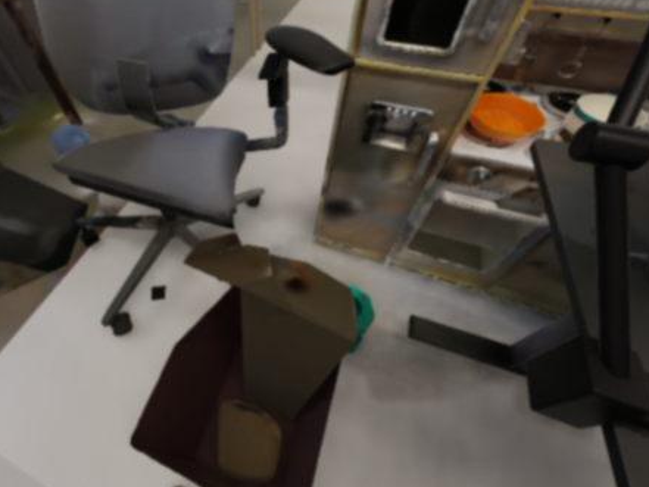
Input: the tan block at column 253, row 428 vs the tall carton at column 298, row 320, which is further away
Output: The tan block
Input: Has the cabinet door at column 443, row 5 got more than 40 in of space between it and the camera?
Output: No
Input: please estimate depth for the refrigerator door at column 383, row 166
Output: Approximately 36.3 in
